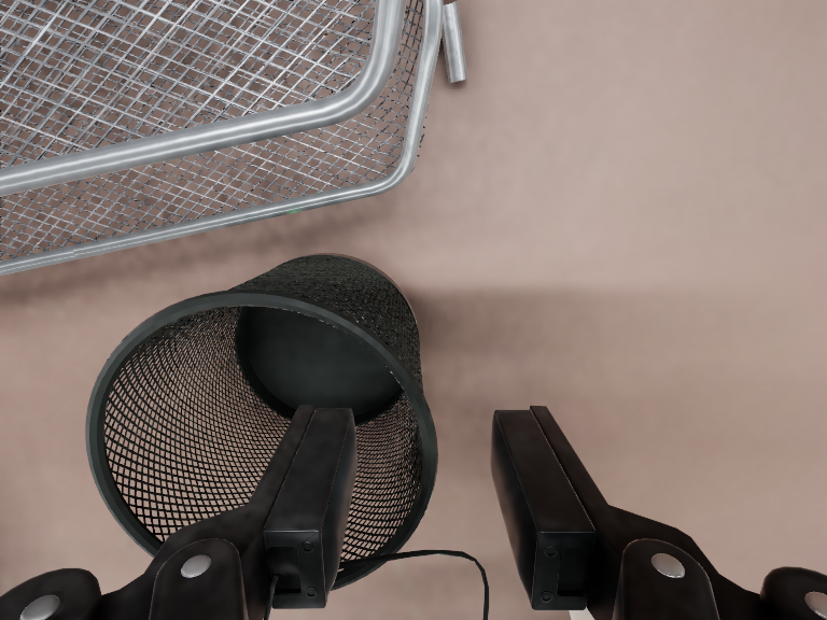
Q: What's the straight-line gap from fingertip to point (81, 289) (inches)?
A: 6.9 inches
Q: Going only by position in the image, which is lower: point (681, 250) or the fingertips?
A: The fingertips
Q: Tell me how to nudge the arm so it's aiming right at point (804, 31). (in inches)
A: 6.0 inches right; 5.1 inches up
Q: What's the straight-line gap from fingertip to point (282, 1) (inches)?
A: 6.7 inches
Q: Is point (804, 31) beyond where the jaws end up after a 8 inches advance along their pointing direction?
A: No
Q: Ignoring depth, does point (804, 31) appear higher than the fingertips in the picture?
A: Yes
